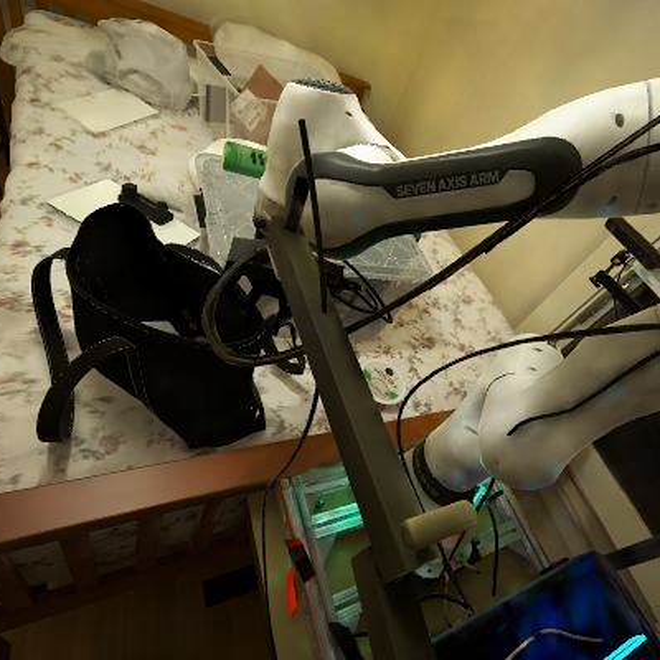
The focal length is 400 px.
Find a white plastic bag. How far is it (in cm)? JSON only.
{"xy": [137, 58], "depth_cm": 137.0}
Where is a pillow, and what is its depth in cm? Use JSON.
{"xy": [65, 48], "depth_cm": 143.0}
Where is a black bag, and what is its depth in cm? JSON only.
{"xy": [108, 287], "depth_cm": 74.7}
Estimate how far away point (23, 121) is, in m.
1.153
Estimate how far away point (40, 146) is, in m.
1.111
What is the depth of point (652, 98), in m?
0.309
